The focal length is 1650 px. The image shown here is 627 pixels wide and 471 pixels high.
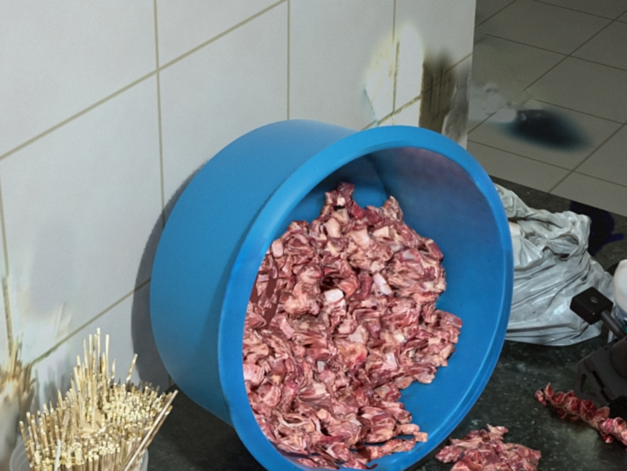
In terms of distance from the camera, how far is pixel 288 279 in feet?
7.692

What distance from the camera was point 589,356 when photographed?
2.159 meters

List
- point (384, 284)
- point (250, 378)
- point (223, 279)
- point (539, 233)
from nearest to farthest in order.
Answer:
1. point (223, 279)
2. point (250, 378)
3. point (384, 284)
4. point (539, 233)

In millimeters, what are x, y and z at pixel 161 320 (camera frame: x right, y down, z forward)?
(-203, 113, 2194)

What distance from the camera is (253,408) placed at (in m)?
2.227

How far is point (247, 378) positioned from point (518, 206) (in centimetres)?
62.9

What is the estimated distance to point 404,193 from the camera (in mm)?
2414

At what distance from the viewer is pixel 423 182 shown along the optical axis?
233.8 centimetres

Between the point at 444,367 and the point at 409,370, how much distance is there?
52 millimetres

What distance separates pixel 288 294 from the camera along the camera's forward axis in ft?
7.714

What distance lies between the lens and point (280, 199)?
2010 mm

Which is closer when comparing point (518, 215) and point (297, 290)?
point (297, 290)

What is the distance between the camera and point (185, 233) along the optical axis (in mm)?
2154

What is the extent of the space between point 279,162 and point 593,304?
45.7 cm

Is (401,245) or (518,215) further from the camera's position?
(518,215)

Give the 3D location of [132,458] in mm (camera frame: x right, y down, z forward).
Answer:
(-218, 268, 1985)

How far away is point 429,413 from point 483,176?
35.6 centimetres

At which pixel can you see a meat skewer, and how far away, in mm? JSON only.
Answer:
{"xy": [589, 411], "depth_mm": 2356}
